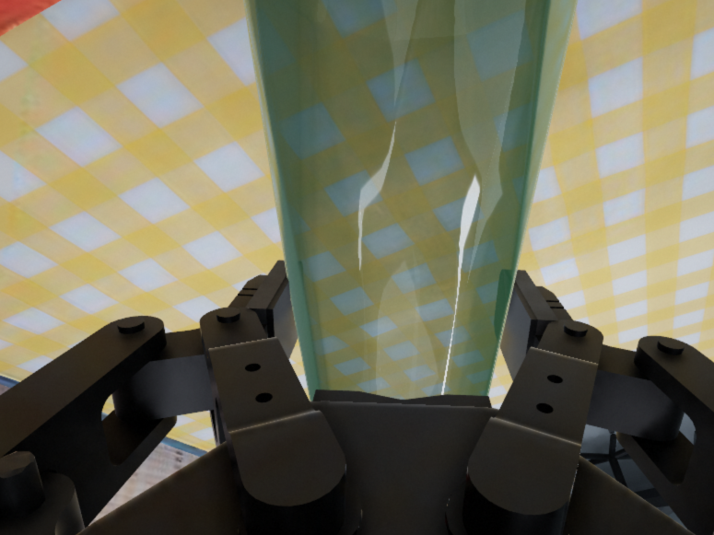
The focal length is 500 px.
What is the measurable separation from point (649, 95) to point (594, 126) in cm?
3.3

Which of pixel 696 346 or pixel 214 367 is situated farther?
pixel 696 346

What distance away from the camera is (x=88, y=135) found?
0.279m

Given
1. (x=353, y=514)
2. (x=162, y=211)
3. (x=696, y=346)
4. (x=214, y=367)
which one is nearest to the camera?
(x=353, y=514)

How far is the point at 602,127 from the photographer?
0.947ft

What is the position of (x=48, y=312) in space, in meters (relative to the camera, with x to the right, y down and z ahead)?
(-0.234, 0.035, 0.403)

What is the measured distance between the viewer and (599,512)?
62 mm

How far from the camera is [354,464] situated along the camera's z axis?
71 mm

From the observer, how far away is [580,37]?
0.244 metres

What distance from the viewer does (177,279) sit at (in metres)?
0.380

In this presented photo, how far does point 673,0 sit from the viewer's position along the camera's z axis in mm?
231

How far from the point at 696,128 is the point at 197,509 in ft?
1.134

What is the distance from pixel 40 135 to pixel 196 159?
3.01 inches

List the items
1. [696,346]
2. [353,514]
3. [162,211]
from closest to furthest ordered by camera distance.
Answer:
[353,514]
[162,211]
[696,346]

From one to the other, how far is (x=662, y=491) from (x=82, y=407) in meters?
0.107

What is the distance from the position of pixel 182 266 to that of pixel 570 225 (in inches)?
11.22

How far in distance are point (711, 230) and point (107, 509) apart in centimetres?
73.3

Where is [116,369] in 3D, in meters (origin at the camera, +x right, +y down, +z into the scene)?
(-0.043, 0.019, 0.094)

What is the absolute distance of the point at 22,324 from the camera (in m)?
0.413

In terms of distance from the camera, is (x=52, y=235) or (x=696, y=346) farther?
(x=696, y=346)

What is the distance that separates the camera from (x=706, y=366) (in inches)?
3.64

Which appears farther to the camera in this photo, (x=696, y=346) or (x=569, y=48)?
(x=696, y=346)

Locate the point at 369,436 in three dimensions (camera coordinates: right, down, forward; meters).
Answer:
(0.002, 0.026, 0.076)
